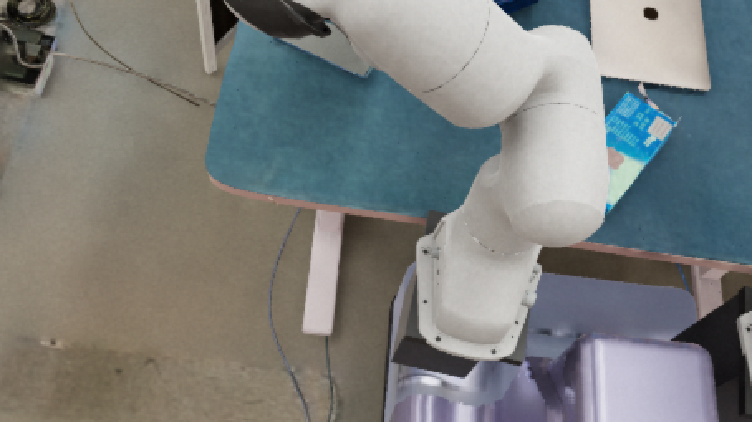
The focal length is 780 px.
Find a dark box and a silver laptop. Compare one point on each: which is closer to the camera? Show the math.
Dark box: at (4, 68), depth ≈ 191.3 cm
Silver laptop: at (653, 47), depth ≈ 136.4 cm
Depths: 136.4 < 191.3
Answer: silver laptop
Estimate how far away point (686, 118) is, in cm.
132.9
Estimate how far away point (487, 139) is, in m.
1.243
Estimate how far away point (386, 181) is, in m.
1.182
